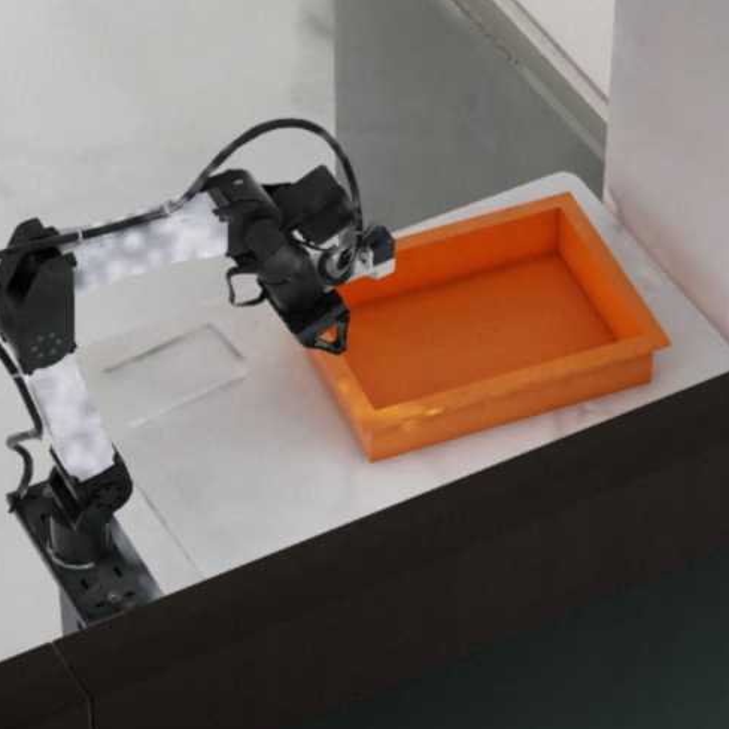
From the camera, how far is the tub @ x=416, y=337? 4.44 meters
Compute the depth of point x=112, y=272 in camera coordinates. 3.90 meters
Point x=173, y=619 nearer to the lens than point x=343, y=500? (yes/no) yes
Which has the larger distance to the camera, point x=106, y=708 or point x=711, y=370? point x=711, y=370
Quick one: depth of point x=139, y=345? 4.44 meters
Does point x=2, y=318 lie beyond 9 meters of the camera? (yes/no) no
